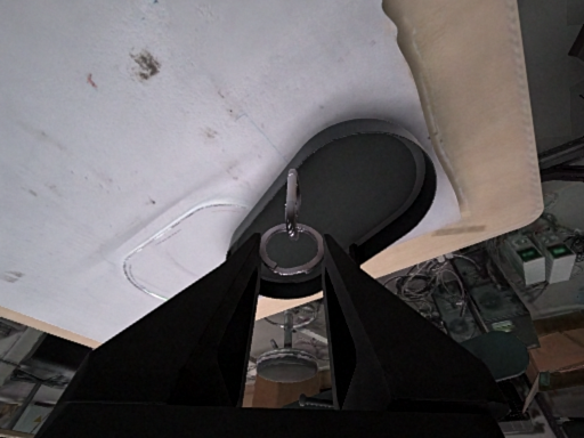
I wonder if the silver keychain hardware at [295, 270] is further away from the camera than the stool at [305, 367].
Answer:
no
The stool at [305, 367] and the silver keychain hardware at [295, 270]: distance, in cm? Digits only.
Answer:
129.4
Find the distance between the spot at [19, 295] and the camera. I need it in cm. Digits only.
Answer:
48.3
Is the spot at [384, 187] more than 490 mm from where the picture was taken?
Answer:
no
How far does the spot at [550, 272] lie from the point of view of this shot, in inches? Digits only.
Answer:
45.5
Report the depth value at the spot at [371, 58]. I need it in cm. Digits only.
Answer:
21.1
